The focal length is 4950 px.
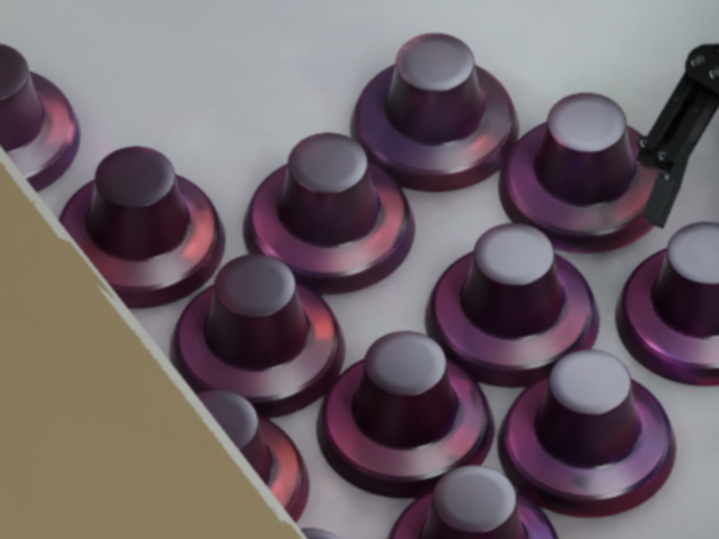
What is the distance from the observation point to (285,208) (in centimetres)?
224.6

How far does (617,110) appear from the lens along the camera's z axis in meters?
2.251

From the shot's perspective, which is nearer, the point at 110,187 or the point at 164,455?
the point at 164,455

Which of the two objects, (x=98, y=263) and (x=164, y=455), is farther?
(x=98, y=263)

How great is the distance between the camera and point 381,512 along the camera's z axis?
2.167m

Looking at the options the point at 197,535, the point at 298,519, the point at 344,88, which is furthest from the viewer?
the point at 344,88

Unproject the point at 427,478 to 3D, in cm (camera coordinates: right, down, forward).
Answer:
(3.0, 9.2, 216.6)

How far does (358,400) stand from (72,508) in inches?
16.89

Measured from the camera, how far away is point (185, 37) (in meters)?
2.345

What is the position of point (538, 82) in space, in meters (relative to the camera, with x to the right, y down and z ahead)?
(0.084, -0.088, 2.325)

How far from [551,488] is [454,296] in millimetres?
113

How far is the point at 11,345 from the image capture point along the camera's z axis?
180.5 cm

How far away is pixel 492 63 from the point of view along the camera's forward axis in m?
2.333

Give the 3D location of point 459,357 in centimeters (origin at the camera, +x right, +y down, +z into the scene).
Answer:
(4.5, 3.9, 221.0)

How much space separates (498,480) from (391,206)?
0.190 meters

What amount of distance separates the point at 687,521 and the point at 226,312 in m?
0.222

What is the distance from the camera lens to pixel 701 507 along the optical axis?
2167 millimetres

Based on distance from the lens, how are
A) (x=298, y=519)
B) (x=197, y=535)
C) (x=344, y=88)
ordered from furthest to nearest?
(x=344, y=88) > (x=298, y=519) > (x=197, y=535)

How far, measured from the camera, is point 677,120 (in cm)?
218.6

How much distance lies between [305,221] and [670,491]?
210 millimetres

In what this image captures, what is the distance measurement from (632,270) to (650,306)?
0.037 metres

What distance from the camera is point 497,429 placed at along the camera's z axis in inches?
86.42

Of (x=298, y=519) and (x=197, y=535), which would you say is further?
(x=298, y=519)
